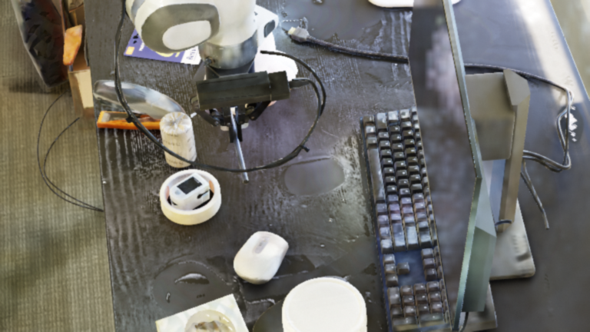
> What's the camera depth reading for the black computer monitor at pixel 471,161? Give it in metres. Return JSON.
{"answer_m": 2.02}
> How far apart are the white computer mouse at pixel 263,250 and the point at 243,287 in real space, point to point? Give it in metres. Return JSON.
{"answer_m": 0.06}
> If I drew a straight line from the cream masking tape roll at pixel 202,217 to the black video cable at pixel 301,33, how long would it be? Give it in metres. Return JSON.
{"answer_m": 0.44}
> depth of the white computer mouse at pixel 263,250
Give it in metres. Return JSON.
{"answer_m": 2.40}
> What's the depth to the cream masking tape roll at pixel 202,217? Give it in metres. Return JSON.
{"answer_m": 2.48}
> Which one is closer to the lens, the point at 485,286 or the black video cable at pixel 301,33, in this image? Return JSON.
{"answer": "point at 485,286"}
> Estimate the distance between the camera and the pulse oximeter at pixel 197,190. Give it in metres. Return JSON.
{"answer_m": 2.49}
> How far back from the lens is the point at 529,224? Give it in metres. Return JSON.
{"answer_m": 2.46}
